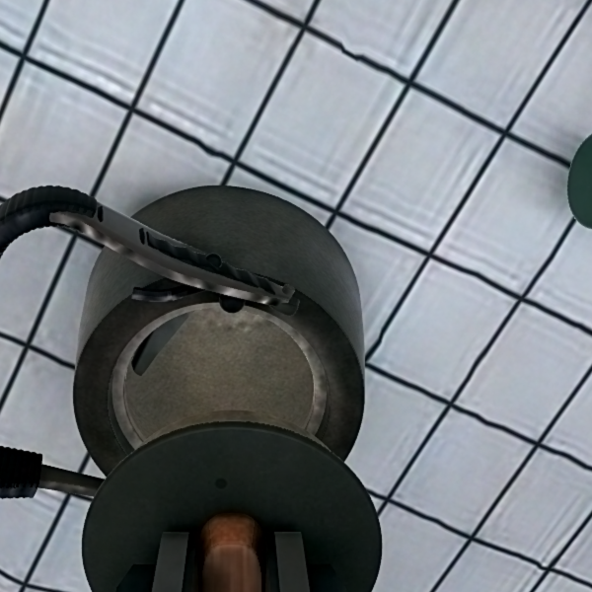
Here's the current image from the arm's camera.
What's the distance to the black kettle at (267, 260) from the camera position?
16.7 centimetres, roughly.
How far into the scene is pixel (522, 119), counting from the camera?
20.6 centimetres or so.
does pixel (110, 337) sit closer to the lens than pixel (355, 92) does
Yes.
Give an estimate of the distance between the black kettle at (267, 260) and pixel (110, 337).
The distance is about 4.6 centimetres.
